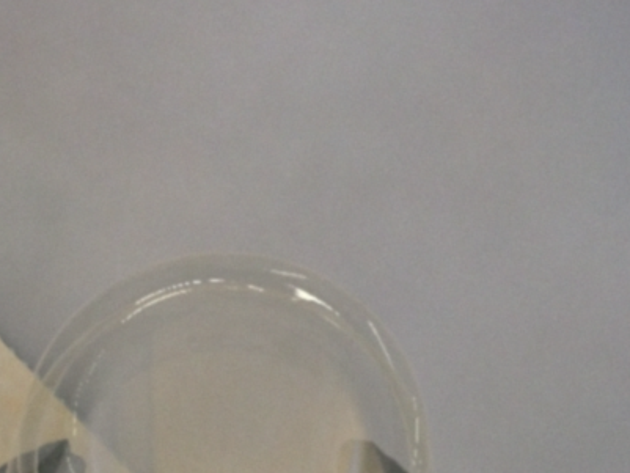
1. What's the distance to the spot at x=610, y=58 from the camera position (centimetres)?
29.2 centimetres
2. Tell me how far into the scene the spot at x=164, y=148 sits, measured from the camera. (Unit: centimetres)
37.7 centimetres
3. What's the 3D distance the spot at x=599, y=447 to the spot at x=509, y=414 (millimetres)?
33 millimetres
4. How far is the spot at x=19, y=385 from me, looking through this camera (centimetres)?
46.0 centimetres
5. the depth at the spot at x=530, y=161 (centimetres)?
31.9 centimetres
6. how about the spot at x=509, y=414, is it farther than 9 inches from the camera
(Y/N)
Y
